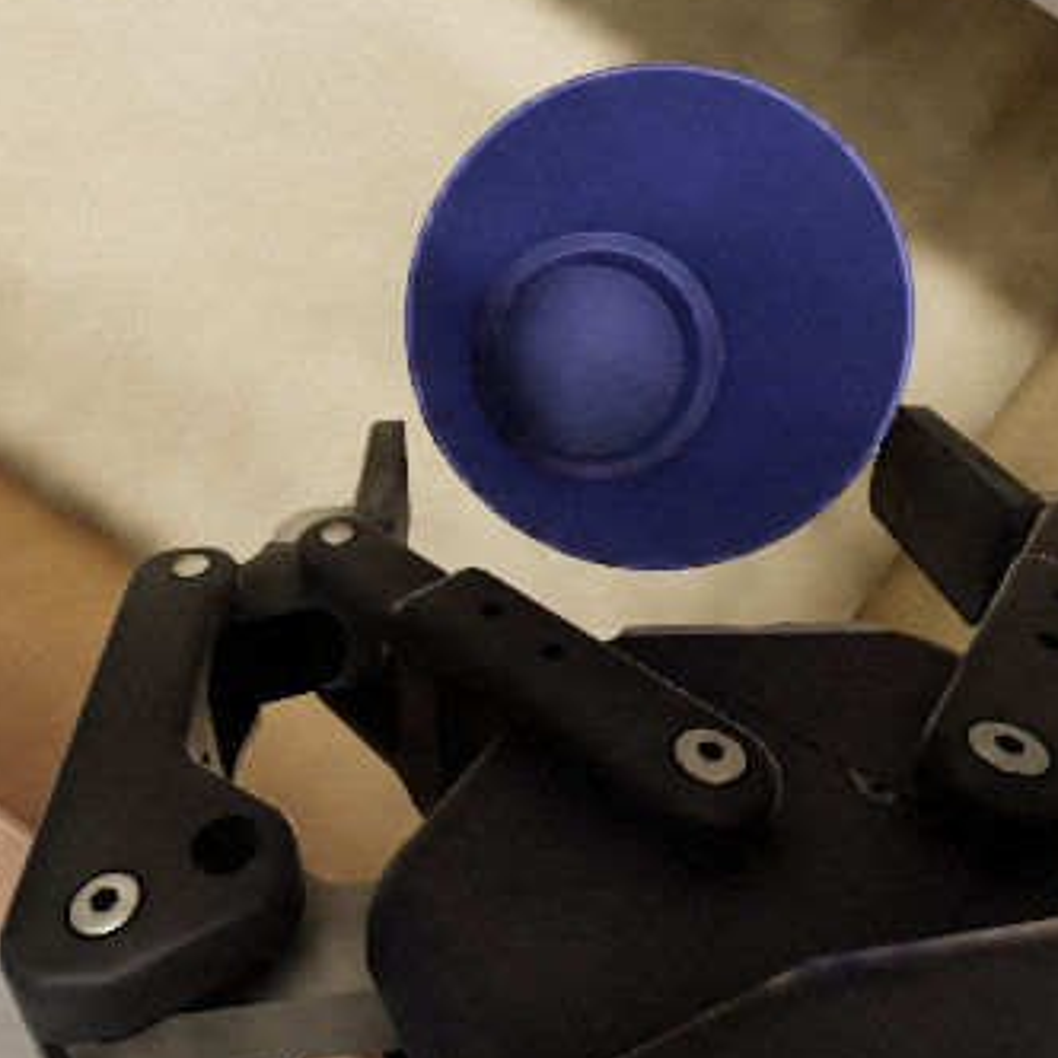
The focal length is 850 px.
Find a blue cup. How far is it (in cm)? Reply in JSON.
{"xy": [635, 227], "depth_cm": 18.5}
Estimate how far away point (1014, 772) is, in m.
0.070
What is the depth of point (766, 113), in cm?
13.3
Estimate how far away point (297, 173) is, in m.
0.242
